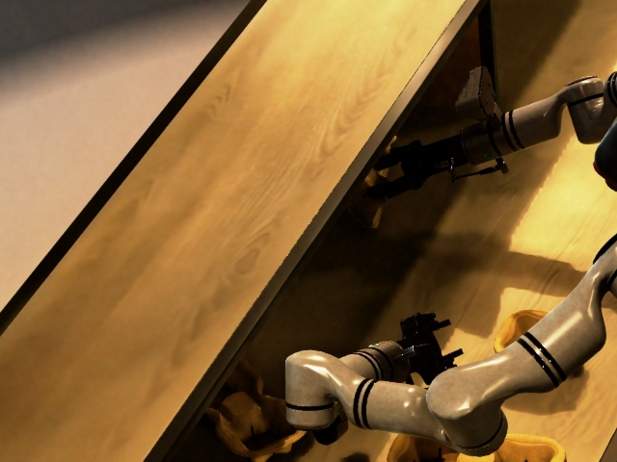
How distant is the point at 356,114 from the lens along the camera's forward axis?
3945 mm

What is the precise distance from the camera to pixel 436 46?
13.337ft

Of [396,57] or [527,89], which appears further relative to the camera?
[527,89]

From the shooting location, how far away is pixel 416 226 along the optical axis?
13.863 ft

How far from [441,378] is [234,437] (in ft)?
1.913

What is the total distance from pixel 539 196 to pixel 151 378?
3.053ft

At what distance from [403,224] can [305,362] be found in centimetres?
85.8

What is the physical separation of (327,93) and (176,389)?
25.31 inches

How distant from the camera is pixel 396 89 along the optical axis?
398.5cm

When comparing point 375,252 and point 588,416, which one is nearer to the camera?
point 588,416

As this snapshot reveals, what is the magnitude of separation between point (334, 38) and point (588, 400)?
2.083 feet

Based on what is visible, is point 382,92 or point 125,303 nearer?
point 125,303

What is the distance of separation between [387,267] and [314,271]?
10.2 cm

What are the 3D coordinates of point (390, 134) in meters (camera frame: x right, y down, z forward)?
(0.109, -0.129, 3.914)

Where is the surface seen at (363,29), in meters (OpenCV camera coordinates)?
(0.077, -0.282, 4.115)

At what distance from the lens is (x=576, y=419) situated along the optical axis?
3.846 meters

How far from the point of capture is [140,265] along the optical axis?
3707 millimetres

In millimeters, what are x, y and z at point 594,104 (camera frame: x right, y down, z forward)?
(395, -175, 4070)

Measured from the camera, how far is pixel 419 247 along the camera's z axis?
4.183m

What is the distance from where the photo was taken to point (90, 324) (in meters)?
3.615

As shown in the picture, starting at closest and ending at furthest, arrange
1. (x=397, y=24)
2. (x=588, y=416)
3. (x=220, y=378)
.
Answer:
(x=220, y=378), (x=588, y=416), (x=397, y=24)

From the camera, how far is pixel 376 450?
383.1cm

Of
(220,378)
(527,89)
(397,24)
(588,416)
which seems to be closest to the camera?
(220,378)
